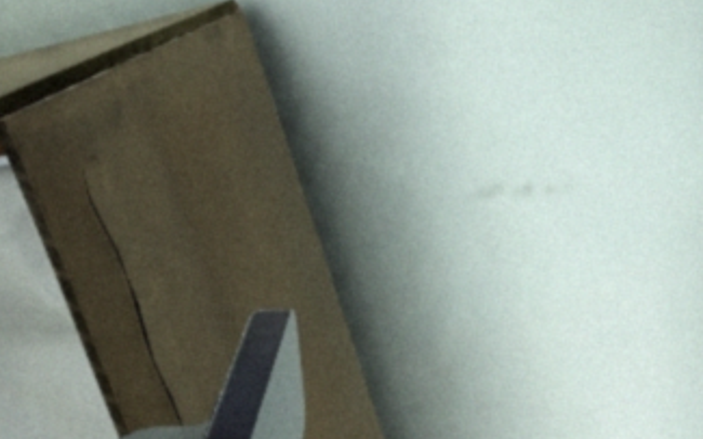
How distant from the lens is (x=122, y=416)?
0.254 meters

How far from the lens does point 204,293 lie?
11.38 inches

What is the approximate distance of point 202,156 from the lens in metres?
0.300

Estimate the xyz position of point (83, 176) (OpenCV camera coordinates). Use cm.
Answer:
(-5.1, -0.8, 25.7)

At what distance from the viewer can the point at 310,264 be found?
34.0 cm

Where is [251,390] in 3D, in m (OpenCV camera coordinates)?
(-0.013, 0.022, 0.172)

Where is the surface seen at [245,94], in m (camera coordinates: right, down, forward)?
(-0.026, -0.031, 0.325)

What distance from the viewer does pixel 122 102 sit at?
274mm

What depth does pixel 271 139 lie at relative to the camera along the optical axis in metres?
0.334

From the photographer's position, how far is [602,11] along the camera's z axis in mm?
314

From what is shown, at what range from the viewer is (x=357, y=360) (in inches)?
14.04

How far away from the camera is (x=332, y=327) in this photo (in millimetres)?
345
